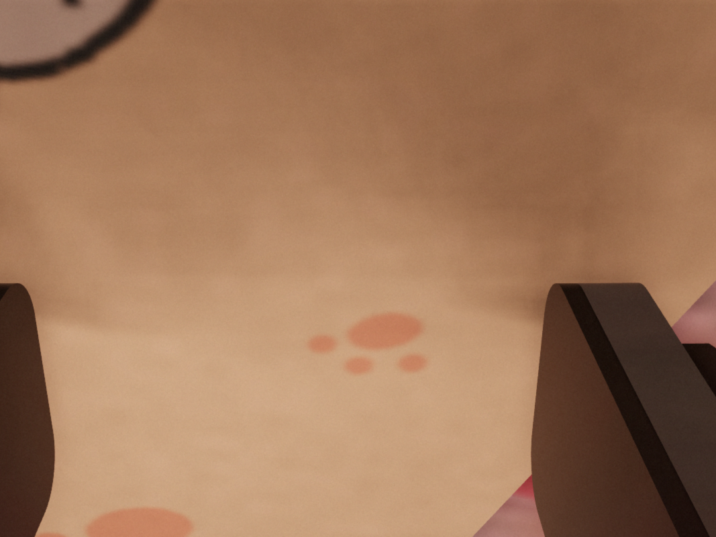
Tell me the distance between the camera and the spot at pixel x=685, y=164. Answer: ~8.5 cm
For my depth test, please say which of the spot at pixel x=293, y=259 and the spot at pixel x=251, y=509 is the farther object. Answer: The spot at pixel x=251, y=509
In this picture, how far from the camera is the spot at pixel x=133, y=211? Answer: ~8.9 cm
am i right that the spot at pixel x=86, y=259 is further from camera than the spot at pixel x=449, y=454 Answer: No
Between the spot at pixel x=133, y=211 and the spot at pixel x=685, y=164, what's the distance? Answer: ~4.9 cm
